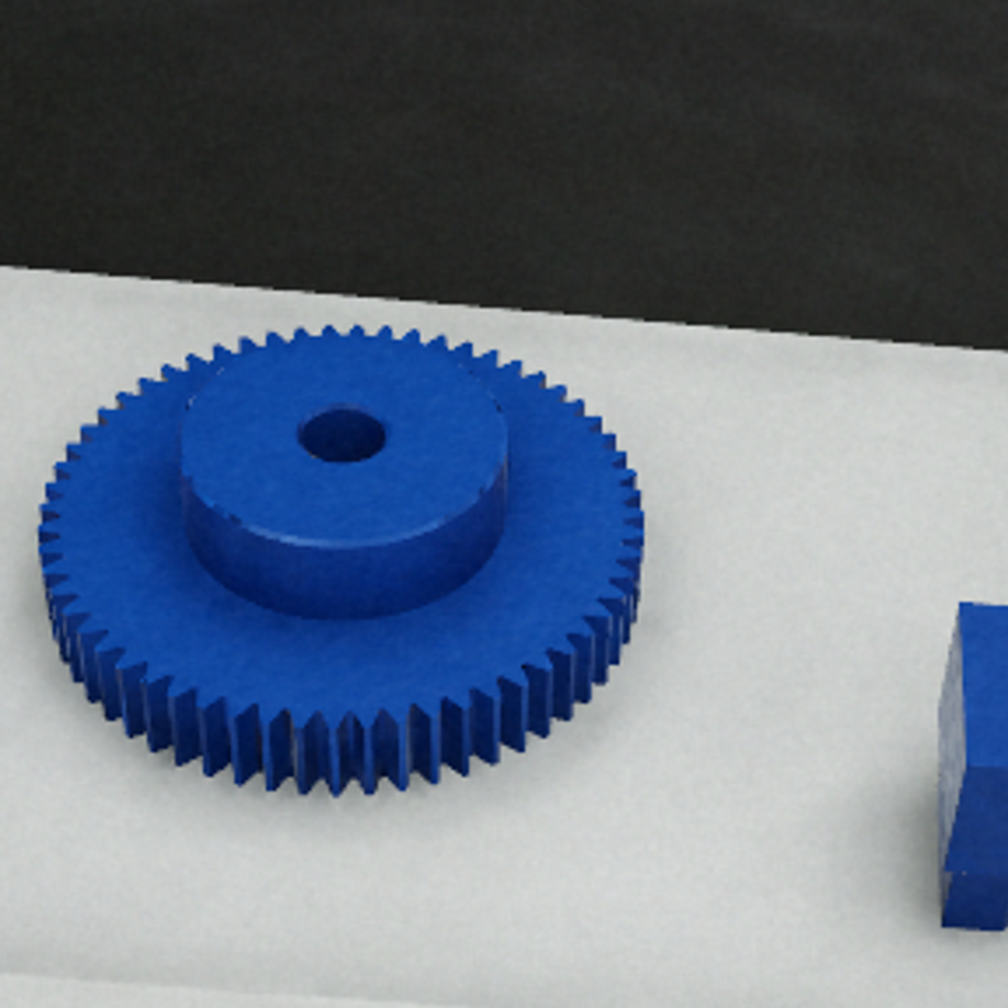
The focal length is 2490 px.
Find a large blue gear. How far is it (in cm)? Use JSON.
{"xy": [190, 540], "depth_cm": 25.0}
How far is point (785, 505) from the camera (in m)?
0.278
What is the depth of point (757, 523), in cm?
27.6
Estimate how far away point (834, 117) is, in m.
0.346
